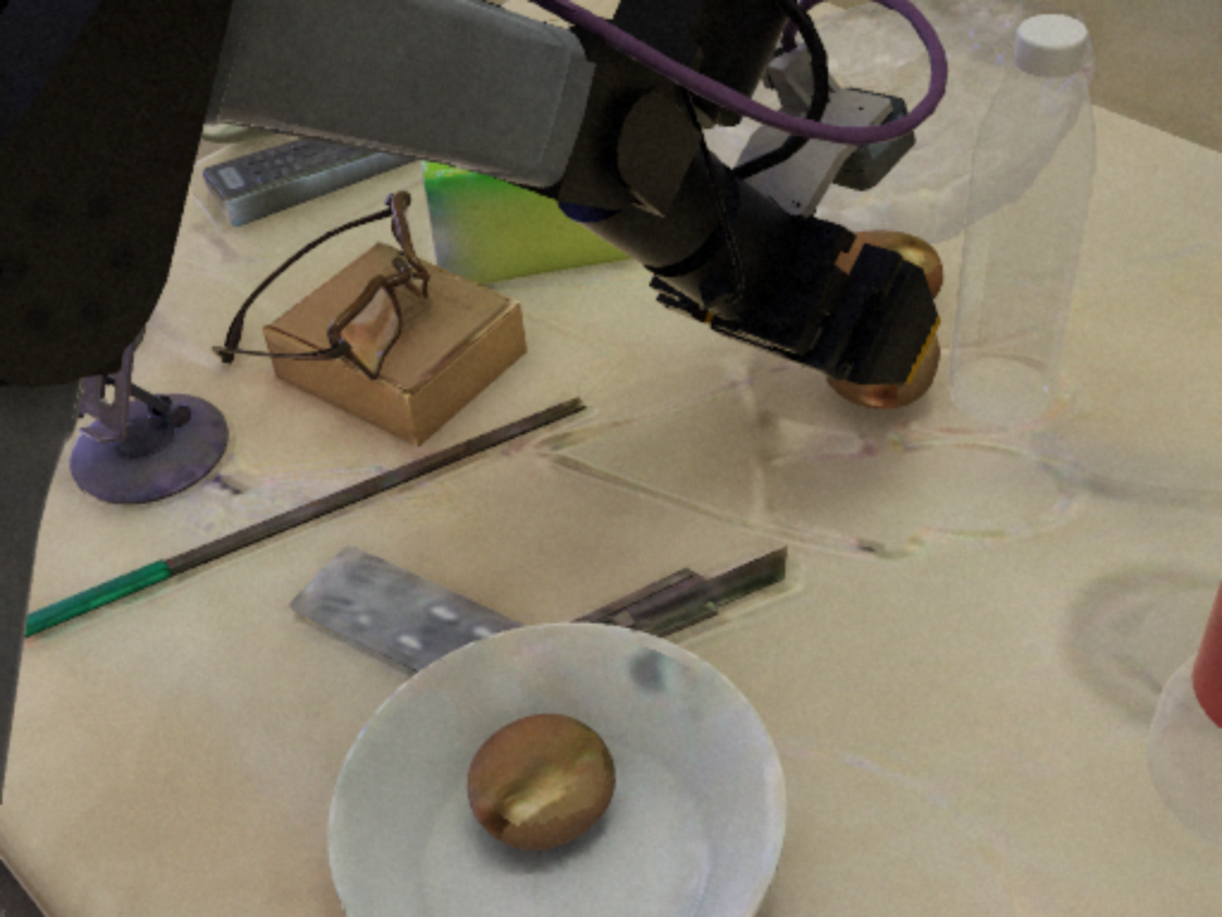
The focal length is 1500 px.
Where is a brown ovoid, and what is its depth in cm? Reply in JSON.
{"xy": [545, 794], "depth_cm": 58.4}
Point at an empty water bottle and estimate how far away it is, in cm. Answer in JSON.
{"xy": [1037, 280], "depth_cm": 70.4}
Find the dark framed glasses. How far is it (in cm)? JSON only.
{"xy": [349, 333], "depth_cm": 76.3}
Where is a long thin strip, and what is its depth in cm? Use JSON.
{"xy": [414, 469], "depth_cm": 77.8}
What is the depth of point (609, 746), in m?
0.639
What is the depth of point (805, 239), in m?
0.674
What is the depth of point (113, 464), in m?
0.791
